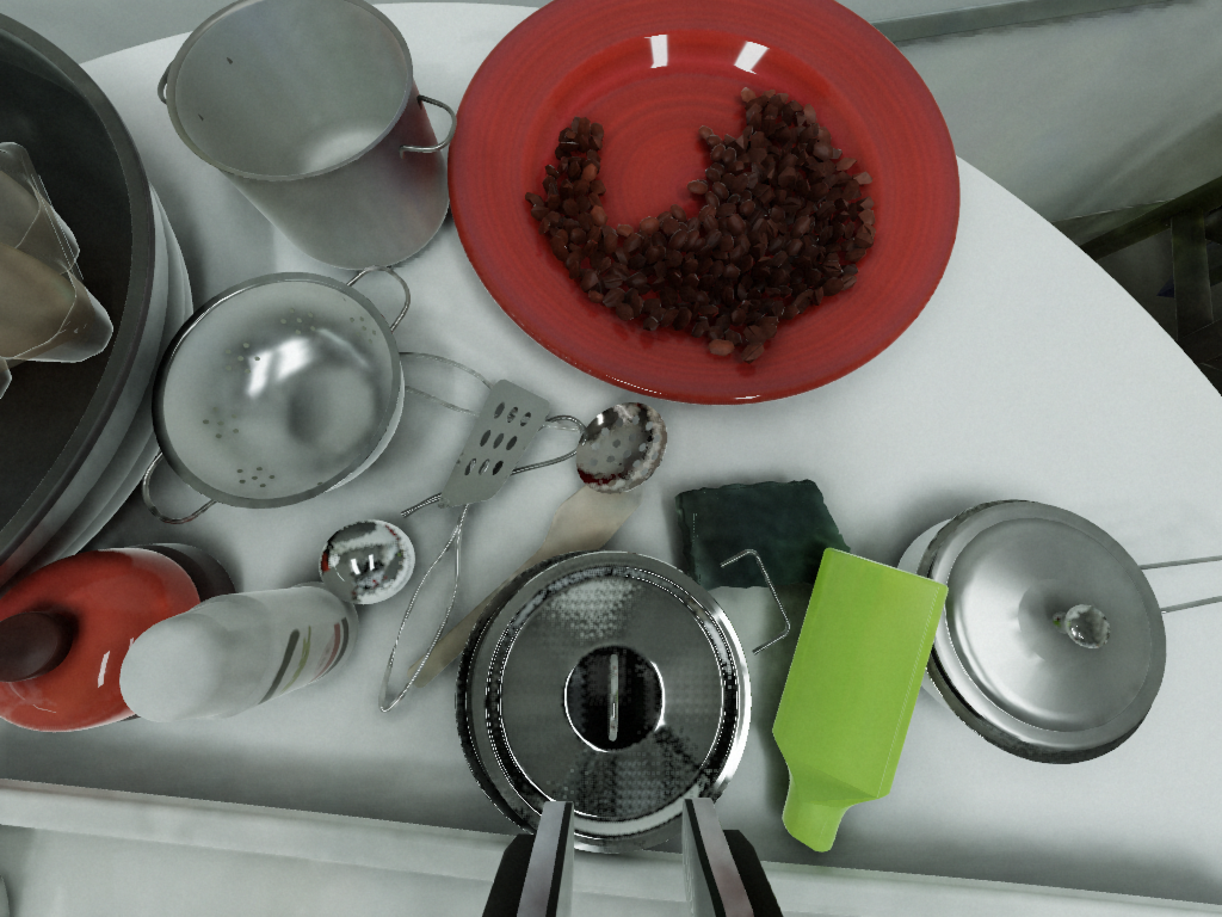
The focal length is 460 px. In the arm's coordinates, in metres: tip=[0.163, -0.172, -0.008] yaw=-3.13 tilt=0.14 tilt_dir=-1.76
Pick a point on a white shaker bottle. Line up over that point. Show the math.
White shaker bottle: at (297, 632)
Where the gripper would land: (618, 750)
Error right in the image ≈ -0.116 m
Error up in the image ≈ 0.037 m
Image right, in the arm's axes = (cos(yaw), sin(yaw)) = (cos(-3.13), sin(-3.13)) = (-1.000, -0.012)
Image up, in the arm's axes = (-sin(yaw), cos(yaw)) = (0.012, -1.000)
Move = error right * image right + error up * image up = -0.116 * (-1.000, -0.012) + 0.037 * (0.012, -1.000) = (0.116, -0.036) m
New position = tip + move = (0.163, -0.172) + (0.116, -0.036) = (0.279, -0.208) m
Length of the move = sqrt(0.116^2 + (-0.036)^2) = 0.121 m
Already lined up (within 0.02 m)? 0.121 >= 0.02, so no
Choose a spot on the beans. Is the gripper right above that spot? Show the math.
Beans: at (685, 244)
Where the gripper would land: (618, 750)
Error right in the image ≈ 0.037 m
Error up in the image ≈ 0.221 m
Image right, in the arm's axes = (cos(yaw), sin(yaw)) = (cos(-3.13), sin(-3.13)) = (-1.000, -0.012)
Image up, in the arm's axes = (-sin(yaw), cos(yaw)) = (0.012, -1.000)
Move = error right * image right + error up * image up = 0.037 * (-1.000, -0.012) + 0.221 * (0.012, -1.000) = (-0.034, -0.221) m
New position = tip + move = (0.163, -0.172) + (-0.034, -0.221) = (0.129, -0.393) m
Length of the move = sqrt((-0.034)^2 + (-0.221)^2) = 0.224 m
Lined up (within 0.02 m)? 0.224 >= 0.02, so no
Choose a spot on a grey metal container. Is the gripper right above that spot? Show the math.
Grey metal container: at (271, 122)
Where the gripper would land: (618, 750)
Error right in the image ≈ -0.169 m
Error up in the image ≈ 0.272 m
Image right, in the arm's axes = (cos(yaw), sin(yaw)) = (cos(-3.13), sin(-3.13)) = (-1.000, -0.012)
Image up, in the arm's axes = (-sin(yaw), cos(yaw)) = (0.012, -1.000)
Move = error right * image right + error up * image up = -0.169 * (-1.000, -0.012) + 0.272 * (0.012, -1.000) = (0.172, -0.270) m
New position = tip + move = (0.163, -0.172) + (0.172, -0.270) = (0.335, -0.442) m
Length of the move = sqrt(0.172^2 + (-0.270)^2) = 0.320 m
Lined up (within 0.02 m)? 0.320 >= 0.02, so no
